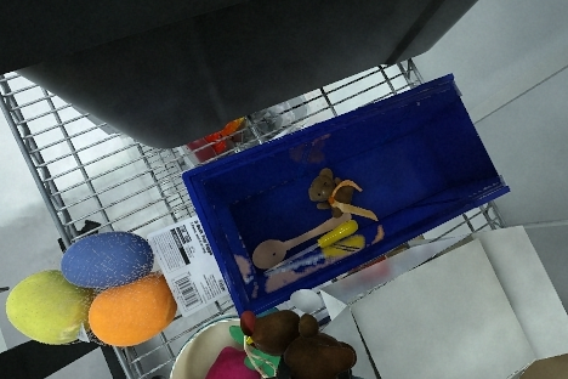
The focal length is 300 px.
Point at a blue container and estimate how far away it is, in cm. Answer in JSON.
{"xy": [397, 174], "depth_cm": 41.8}
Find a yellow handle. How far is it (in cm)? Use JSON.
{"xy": [351, 225], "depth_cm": 37.0}
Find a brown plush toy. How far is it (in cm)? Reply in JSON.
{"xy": [306, 340], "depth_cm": 17.3}
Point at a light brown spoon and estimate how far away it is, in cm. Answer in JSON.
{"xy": [262, 260], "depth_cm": 36.7}
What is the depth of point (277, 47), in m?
0.274
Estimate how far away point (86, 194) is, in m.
1.038
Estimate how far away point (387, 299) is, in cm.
26.2
